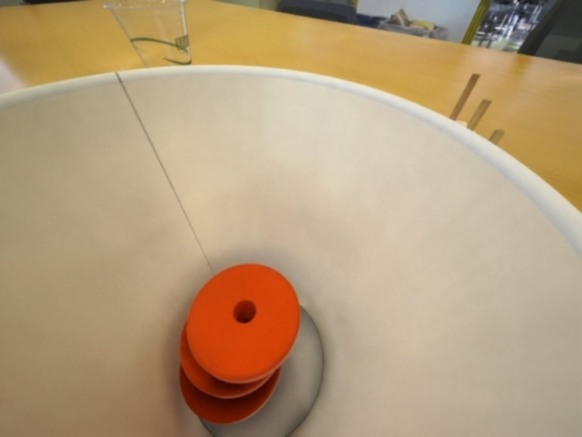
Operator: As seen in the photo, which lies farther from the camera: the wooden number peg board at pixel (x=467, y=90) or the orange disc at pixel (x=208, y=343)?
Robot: wooden number peg board
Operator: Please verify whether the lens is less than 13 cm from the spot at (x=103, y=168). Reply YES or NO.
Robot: YES
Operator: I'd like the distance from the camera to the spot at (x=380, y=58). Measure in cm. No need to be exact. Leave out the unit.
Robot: 49
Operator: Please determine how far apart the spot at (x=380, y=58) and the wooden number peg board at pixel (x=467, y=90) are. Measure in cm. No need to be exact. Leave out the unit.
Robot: 34
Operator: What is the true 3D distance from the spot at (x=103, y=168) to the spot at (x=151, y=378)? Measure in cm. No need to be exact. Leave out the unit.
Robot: 7
